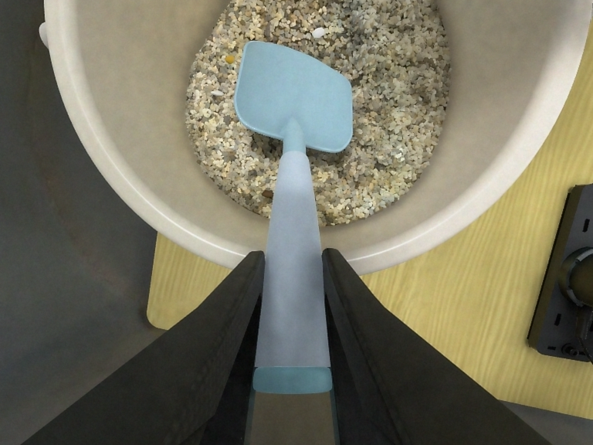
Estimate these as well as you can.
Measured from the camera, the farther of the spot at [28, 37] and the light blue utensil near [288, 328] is the spot at [28, 37].
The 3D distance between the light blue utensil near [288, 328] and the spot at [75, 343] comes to twenty-eight centimetres.
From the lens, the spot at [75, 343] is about twenty-two centimetres away.
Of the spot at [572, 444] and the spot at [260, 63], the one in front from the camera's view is the spot at [260, 63].
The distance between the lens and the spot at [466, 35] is fourteen centimetres.
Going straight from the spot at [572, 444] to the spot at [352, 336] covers forty-three centimetres.
